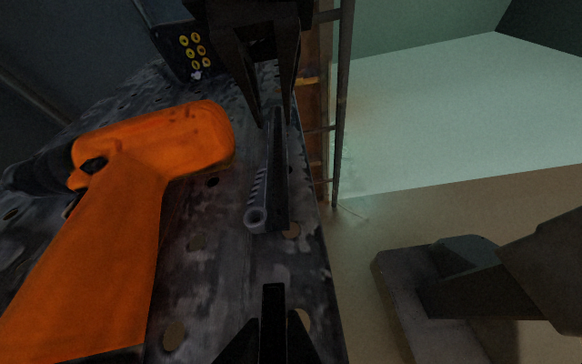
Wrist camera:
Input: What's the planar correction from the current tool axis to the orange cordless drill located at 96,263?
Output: left by 8.4cm; up by 1.8cm
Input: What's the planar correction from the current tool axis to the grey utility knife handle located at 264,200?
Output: left by 1.3cm; up by 4.0cm
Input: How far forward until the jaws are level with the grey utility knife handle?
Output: 6.1cm
